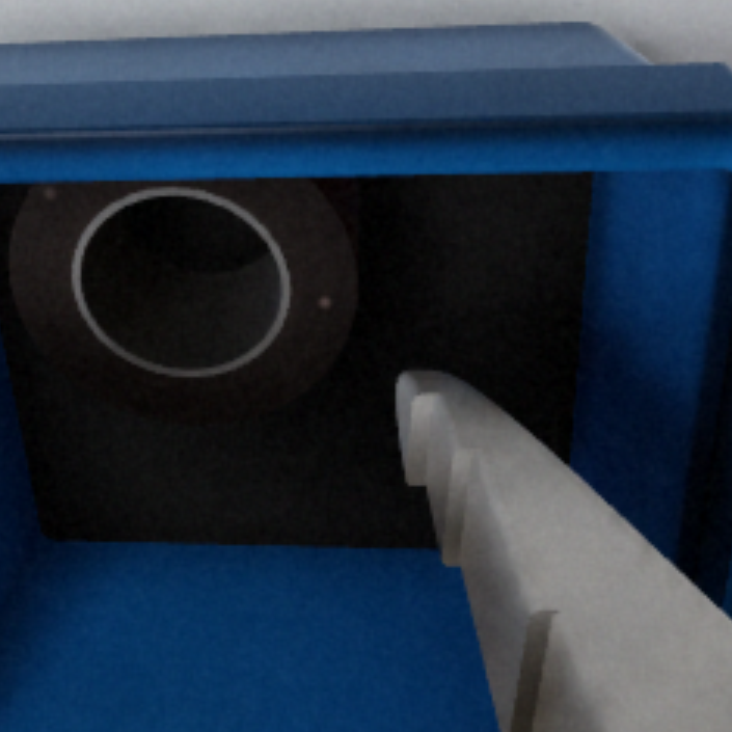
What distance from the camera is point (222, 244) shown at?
16.5cm

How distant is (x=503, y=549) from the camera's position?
95mm

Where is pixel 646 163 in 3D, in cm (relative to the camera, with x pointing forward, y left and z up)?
(10.2, -2.4, 1.8)

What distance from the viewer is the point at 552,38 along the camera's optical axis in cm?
14.0

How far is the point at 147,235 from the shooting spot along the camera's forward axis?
164 mm

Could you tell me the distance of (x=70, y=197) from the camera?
5.23 inches

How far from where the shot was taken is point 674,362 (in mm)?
137

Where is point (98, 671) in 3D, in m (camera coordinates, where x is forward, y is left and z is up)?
(0.181, 0.043, -0.048)

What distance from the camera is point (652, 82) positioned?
0.105m

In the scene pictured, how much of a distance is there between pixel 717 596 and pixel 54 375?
0.102 metres

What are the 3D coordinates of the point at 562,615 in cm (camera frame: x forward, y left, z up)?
(8.8, -1.4, -1.8)

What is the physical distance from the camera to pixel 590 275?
0.167 m

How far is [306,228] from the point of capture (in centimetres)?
13.5
